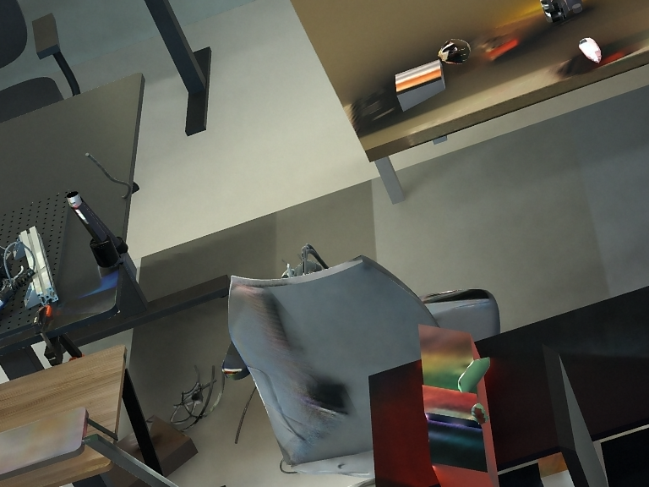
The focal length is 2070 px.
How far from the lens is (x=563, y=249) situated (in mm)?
5686

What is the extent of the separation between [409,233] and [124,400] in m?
1.577

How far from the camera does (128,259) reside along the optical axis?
4976mm

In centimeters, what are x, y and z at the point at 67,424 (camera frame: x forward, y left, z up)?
(430.5, 53.4, -37.6)

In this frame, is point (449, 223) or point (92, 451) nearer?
point (92, 451)

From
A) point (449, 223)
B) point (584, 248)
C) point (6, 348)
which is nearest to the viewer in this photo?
point (6, 348)

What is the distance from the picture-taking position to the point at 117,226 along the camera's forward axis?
5.128 meters

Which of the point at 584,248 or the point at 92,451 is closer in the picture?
the point at 92,451

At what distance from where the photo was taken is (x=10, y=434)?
14.292ft

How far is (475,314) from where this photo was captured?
4767 mm

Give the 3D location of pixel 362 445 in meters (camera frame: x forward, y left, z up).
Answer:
(4.534, -0.082, -0.443)

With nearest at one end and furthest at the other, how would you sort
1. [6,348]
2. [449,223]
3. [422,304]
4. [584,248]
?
[422,304] < [6,348] < [584,248] < [449,223]

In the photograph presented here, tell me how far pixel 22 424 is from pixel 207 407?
114.5 centimetres

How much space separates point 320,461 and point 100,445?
577mm

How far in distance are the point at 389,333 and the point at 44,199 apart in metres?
1.404

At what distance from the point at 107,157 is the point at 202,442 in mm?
808

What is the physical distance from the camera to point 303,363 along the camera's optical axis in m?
4.401

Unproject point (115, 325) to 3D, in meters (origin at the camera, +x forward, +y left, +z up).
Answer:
(6.096, 0.614, -0.242)

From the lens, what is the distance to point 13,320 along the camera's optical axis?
490.0 cm

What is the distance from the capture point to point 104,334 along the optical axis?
6109 mm

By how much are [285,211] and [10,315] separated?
5.422ft

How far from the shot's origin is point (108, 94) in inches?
228.01

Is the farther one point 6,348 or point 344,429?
point 6,348
